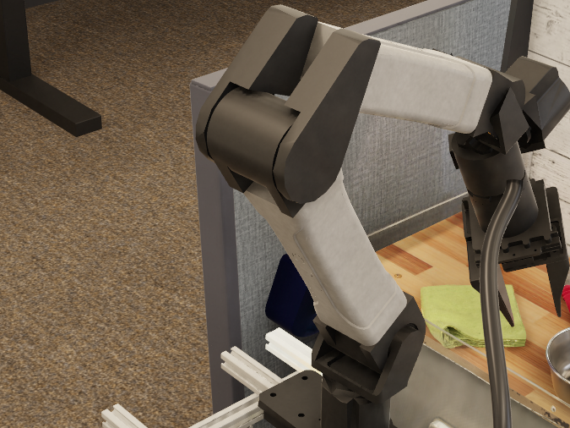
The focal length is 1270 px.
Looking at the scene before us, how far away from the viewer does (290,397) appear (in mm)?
1186

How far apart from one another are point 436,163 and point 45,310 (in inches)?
39.13

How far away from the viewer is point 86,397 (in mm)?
2069

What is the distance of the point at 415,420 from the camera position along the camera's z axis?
4.599 ft

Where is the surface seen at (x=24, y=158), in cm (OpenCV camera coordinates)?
(-56.8, -12.0, 279.5)

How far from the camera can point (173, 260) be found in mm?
2439

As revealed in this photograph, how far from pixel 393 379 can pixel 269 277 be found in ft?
1.151

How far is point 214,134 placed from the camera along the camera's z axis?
90.1 centimetres

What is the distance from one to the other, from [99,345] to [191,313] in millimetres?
182

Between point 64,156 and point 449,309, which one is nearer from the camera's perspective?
point 449,309

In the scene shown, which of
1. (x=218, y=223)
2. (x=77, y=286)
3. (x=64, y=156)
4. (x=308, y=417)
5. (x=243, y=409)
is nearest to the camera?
(x=308, y=417)

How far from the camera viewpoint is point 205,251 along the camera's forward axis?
1.361m

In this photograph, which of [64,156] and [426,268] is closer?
[426,268]

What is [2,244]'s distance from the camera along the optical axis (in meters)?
2.483

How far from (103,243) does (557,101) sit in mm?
1486

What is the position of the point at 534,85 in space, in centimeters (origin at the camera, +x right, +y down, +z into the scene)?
(22.2, -11.3, 111.8)

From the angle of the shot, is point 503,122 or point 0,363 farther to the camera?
point 0,363

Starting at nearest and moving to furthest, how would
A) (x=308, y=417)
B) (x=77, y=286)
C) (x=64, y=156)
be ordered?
(x=308, y=417)
(x=77, y=286)
(x=64, y=156)

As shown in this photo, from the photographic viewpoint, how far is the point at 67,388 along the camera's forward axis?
2.090 m

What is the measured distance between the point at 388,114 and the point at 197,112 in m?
0.363

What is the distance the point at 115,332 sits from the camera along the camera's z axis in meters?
2.229

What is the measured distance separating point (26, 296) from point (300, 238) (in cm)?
146.5

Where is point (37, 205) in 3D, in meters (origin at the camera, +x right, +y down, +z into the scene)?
(-0.506, -0.016, 2.614)
